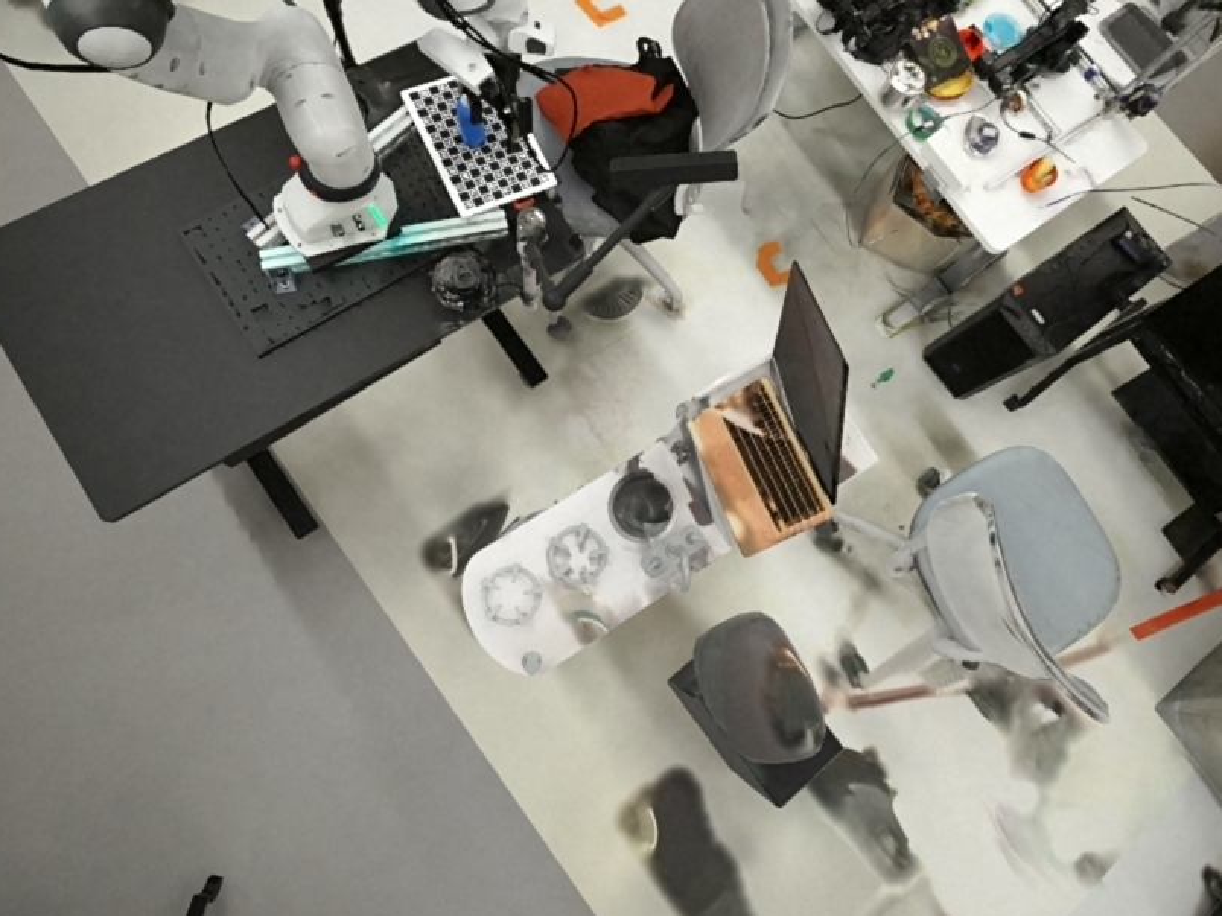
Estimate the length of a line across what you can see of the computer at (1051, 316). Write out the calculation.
Physical size ≈ 21.6 cm
Opposite edges: (1022, 276), (1071, 343)
Size in pixels = √((1071 − 1022)² + (343 − 276)²) = 83 px
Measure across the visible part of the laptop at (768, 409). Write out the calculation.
Physical size ≈ 31.6 cm
Opposite edges: (694, 442), (849, 375)
Size in pixels = √((849 − 694)² + (442 − 375)²) = 169 px
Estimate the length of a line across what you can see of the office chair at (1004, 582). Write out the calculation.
Physical size ≈ 54.5 cm
Opposite edges: (933, 652), (1086, 503)
Size in pixels = √((1086 − 933)² + (652 − 503)²) = 214 px
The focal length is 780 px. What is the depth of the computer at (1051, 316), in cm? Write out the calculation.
Distance = focal length × physical size ÷ size in pixels = 780 × 21.6 ÷ 83 = 203.0 cm
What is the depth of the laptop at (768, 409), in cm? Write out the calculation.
Distance = focal length × physical size ÷ size in pixels = 780 × 31.6 ÷ 169 = 145.8 cm
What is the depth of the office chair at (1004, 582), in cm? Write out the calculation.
Distance = focal length × physical size ÷ size in pixels = 780 × 54.5 ÷ 214 = 198.6 cm
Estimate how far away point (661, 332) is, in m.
2.43
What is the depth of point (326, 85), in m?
1.14
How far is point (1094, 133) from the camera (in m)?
2.06
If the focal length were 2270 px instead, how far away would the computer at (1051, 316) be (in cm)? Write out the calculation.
Distance = focal length × physical size ÷ size in pixels = 2270 × 21.6 ÷ 83 = 590.7 cm
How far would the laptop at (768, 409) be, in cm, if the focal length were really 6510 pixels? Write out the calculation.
Distance = focal length × physical size ÷ size in pixels = 6510 × 31.6 ÷ 169 = 1217.3 cm
